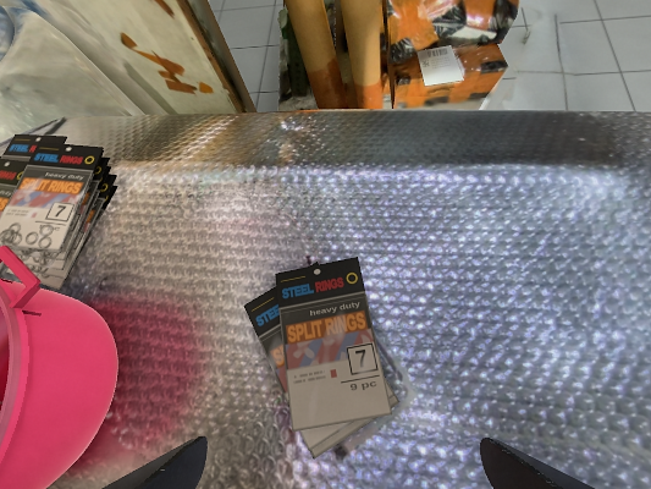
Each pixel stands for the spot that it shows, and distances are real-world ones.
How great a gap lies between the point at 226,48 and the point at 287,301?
55.6 centimetres

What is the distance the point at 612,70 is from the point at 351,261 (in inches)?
64.37

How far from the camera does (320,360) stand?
186 millimetres

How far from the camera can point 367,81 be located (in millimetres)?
560

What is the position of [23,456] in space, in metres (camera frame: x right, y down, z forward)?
(-0.160, 0.113, 0.144)

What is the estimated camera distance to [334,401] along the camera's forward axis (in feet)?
0.58

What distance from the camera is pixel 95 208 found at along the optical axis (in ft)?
0.88

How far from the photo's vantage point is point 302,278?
20.8cm

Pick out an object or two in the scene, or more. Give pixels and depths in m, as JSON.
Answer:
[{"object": "cardboard tube", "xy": [307, 31], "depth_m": 0.523}, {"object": "empty packet", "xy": [255, 311], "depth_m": 0.207}, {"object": "stacked packet", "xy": [61, 174], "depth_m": 0.266}]

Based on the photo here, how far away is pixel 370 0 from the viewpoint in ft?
1.57

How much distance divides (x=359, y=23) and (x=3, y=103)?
56.7cm

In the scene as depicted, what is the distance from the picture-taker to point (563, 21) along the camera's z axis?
1.17m

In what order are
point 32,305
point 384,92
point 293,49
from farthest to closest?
point 293,49 > point 384,92 > point 32,305

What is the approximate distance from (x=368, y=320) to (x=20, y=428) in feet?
0.66

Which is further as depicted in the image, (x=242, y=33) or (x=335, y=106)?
(x=242, y=33)

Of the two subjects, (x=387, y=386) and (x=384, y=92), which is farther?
(x=384, y=92)

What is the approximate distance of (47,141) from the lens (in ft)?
0.94

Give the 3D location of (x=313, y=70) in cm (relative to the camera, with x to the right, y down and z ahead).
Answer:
(-2.4, -37.9, 57.3)
